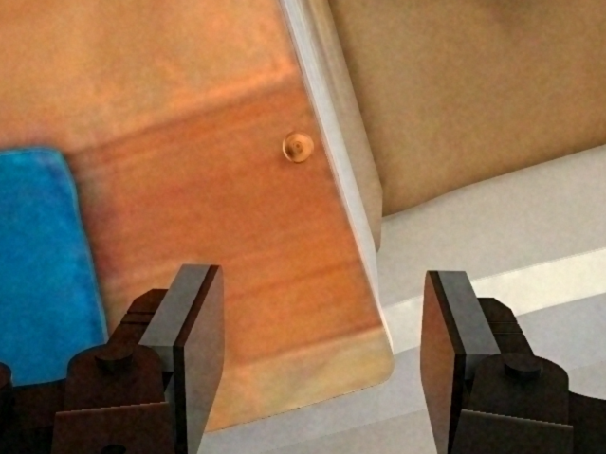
[INFO] distance camera to pixel 279,227: 7.7 inches
[INFO] pixel 3,166 camera distance: 7.4 inches
[INFO] nearest to cam (pixel 246,24|pixel 491,63): pixel 246,24
[INFO] more distant of pixel 461,421 / pixel 206,29: pixel 206,29
[INFO] distance from pixel 206,29 to pixel 246,24: 0.3 inches
